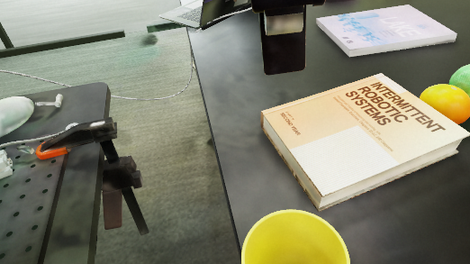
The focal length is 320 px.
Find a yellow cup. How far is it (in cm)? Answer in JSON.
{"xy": [282, 250], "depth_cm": 28.5}
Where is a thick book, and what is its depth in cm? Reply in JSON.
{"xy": [341, 141], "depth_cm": 46.3}
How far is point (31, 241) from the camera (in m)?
0.339
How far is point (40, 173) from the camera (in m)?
0.415
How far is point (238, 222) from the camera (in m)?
0.417
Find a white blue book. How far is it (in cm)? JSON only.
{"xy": [379, 35], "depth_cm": 77.8}
